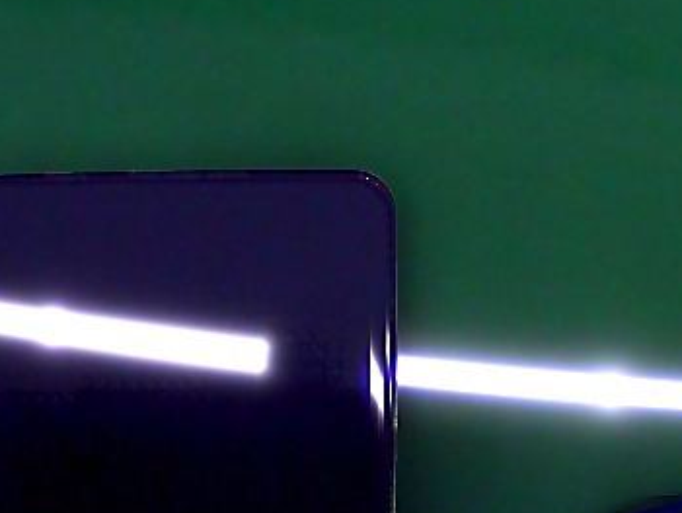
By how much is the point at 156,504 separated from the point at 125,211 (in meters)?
0.048

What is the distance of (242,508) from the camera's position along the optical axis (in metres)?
0.114

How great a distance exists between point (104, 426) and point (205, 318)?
0.97 inches

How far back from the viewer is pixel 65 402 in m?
0.113

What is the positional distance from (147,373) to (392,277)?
42 millimetres

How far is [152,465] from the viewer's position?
0.114 metres

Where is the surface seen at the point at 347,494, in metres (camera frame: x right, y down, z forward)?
(0.001, 0.039, 0.115)

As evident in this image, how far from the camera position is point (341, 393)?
0.116 metres

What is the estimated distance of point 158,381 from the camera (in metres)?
0.114

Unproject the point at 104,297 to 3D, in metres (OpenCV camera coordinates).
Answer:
(-0.038, 0.007, 0.114)

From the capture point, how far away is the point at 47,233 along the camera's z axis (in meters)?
0.113

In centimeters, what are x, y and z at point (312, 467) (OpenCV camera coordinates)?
(-0.4, 3.4, 11.5)

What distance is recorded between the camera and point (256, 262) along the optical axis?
0.378 feet

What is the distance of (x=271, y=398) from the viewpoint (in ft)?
0.377

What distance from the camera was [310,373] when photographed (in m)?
0.115
